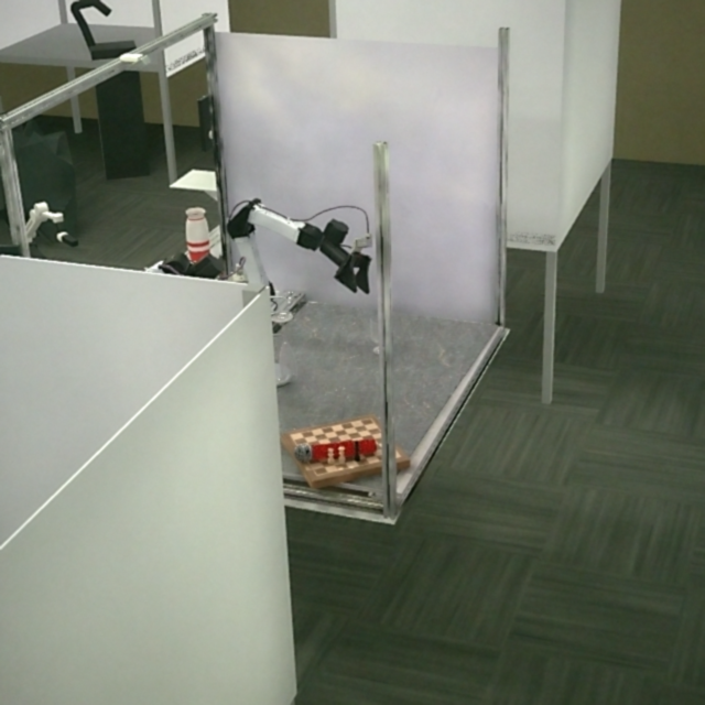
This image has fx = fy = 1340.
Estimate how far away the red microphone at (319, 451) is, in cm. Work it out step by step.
True span: about 16.6 cm
Endpoints: (294, 453), (353, 449)
Span in the image = sqrt((353 - 294)^2 + (453 - 449)^2) = 59 px
Distance = focal length * true span / span in the image = 1340 * 16.6 / 59 = 377.0 cm
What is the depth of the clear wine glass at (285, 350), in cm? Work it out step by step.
True span: about 22.0 cm
Endpoints: (282, 313), (288, 382)
Span in the image = sqrt((288 - 282)^2 + (382 - 313)^2) = 69 px
Distance = focal length * true span / span in the image = 1340 * 22.0 / 69 = 427.2 cm
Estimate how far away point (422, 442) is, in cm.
387.3
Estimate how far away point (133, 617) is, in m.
2.205
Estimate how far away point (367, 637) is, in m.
4.277
